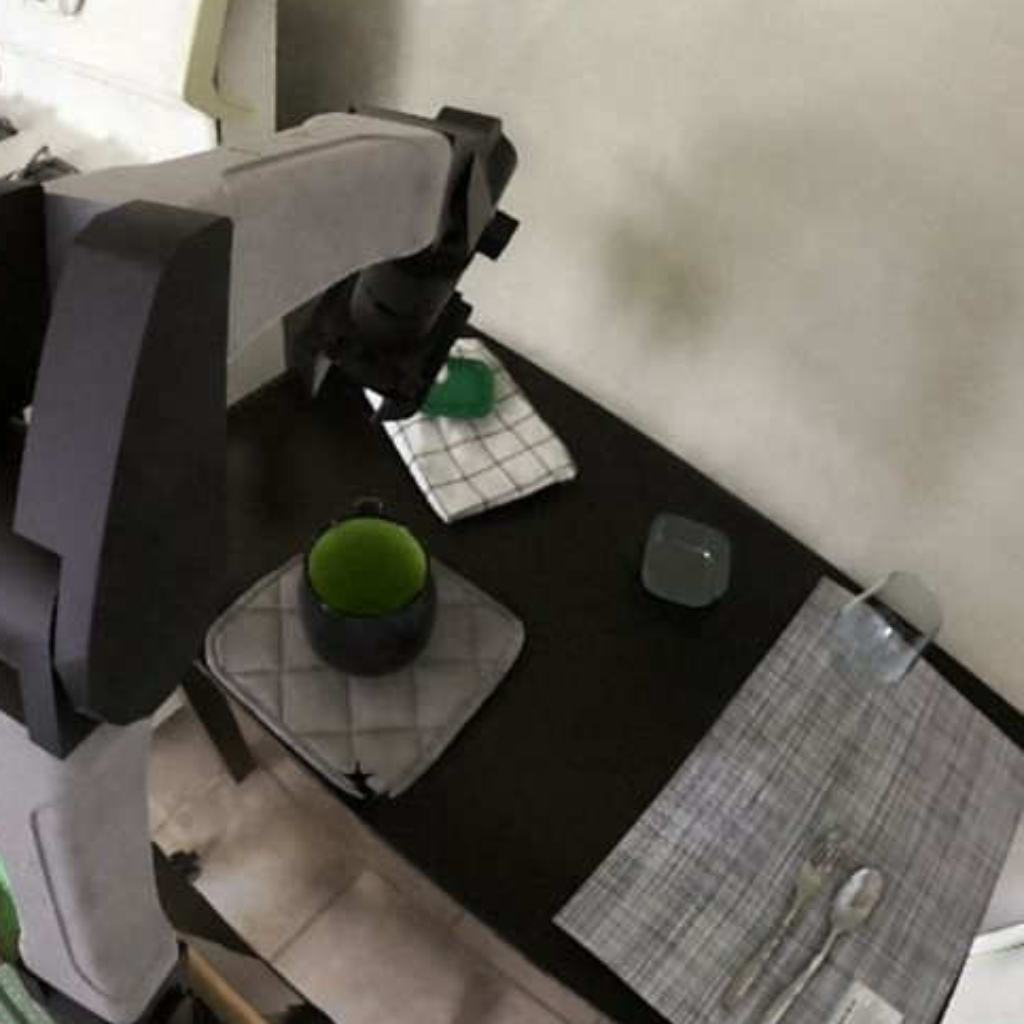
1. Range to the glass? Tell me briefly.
The camera's distance to the glass comes out to 54.4cm.
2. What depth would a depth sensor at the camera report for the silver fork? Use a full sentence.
Seen from the camera, the silver fork lies at a depth of 43.7cm.
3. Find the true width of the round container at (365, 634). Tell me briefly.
The round container at (365, 634) measures 11.4cm across.
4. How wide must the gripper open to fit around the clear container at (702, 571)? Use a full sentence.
The real-world width of the clear container at (702, 571) is close to 8.2cm.
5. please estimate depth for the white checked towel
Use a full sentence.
Measured from the camera, the white checked towel is 69.2cm away.
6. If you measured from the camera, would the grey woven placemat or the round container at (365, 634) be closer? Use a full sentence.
In the comparison between the grey woven placemat and the round container at (365, 634), the closer to the camera is the round container.
